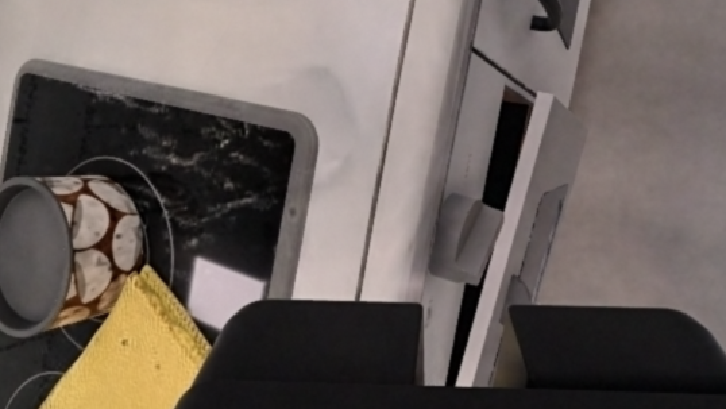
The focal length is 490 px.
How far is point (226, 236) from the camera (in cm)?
19.8
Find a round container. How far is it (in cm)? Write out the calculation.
Pixel: (29, 278)
Edges: (56, 177), (59, 326)
Size in the image = √((59 - 56)² + (326 - 177)²) = 149 px
True size ≈ 6.0 cm
Depth = focal length · true size / size in the image = 490 · 6.0 / 149 = 19.7 cm
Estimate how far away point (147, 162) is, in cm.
21.8
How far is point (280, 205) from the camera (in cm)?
18.9
